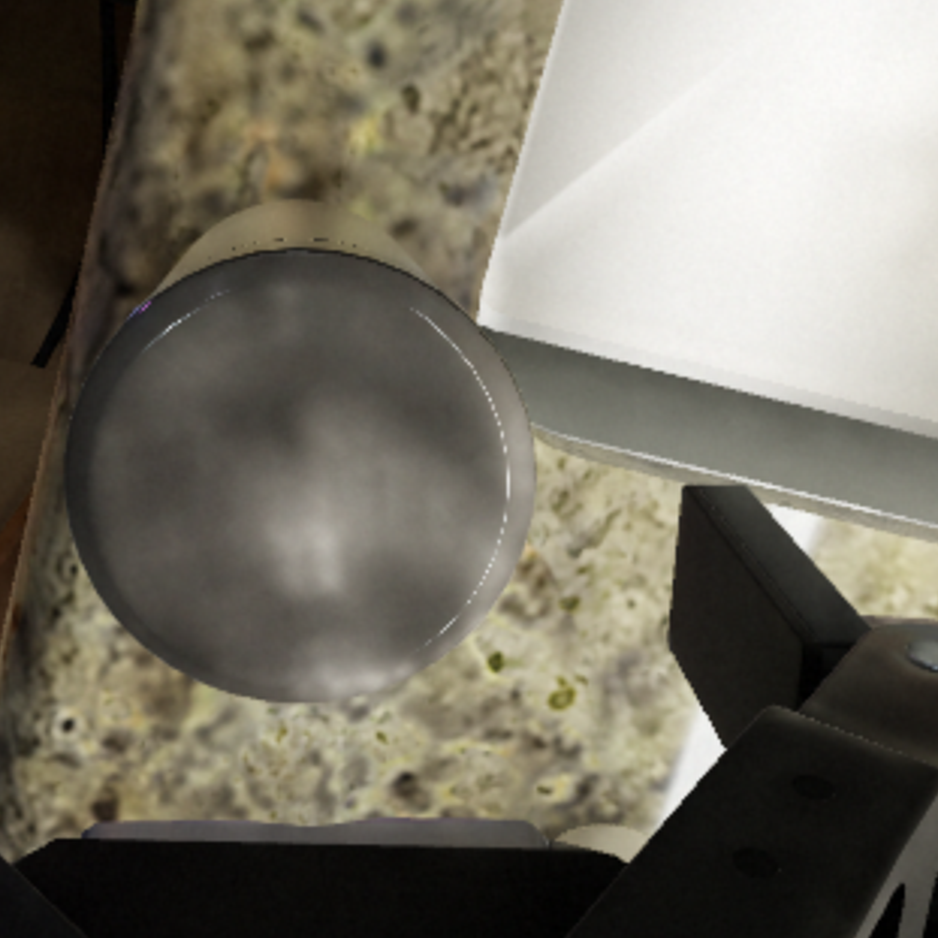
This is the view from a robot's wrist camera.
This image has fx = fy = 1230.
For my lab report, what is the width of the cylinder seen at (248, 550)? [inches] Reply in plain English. Probably around 2.6 inches.
